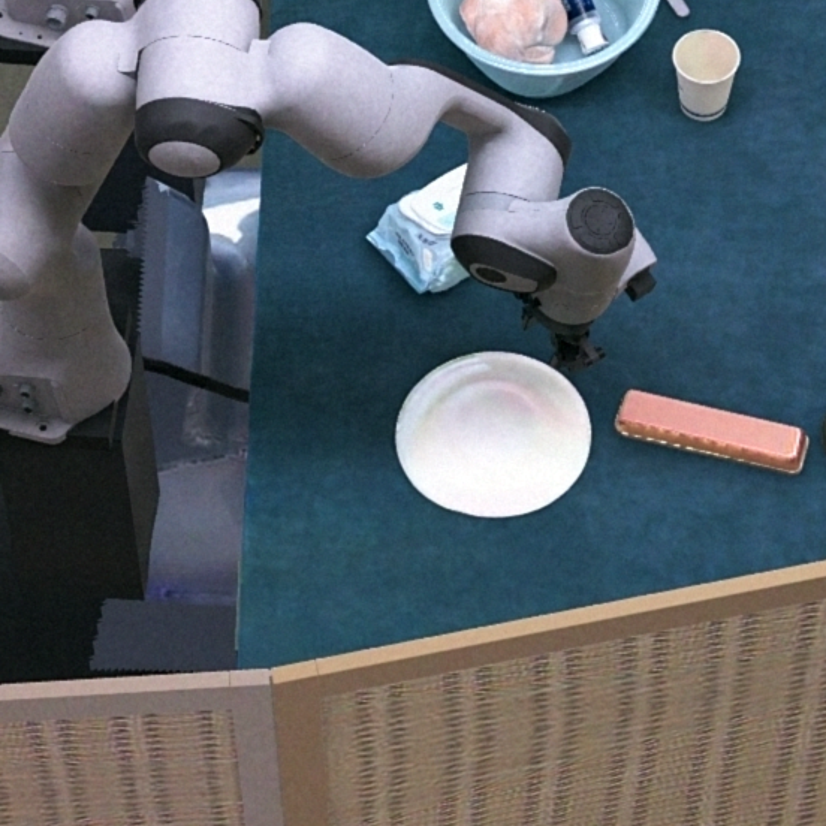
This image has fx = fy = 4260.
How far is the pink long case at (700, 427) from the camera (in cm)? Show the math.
True span: about 20.0 cm
Opposite edges: (621, 409), (804, 451)
Apparent span = sqrt((804 - 621)^2 + (451 - 409)^2) = 188 px
Depth = focal length * true span / apparent span = 4260 * 20.0 / 188 = 453.2 cm
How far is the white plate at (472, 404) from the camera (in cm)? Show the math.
True span: about 20.6 cm
Opposite edges: (396, 434), (591, 434)
Apparent span = 591 - 396 = 195 px
Depth = focal length * true span / apparent span = 4260 * 20.6 / 195 = 450.0 cm
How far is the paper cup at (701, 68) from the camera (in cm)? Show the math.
True span: about 10.2 cm
Opposite edges: (688, 115), (714, 29)
Apparent span = sqrt((714 - 688)^2 + (115 - 29)^2) = 90 px
Depth = focal length * true span / apparent span = 4260 * 10.2 / 90 = 482.8 cm
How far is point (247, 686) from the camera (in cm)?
329.2
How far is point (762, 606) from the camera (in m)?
3.368
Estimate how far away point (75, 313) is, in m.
4.368
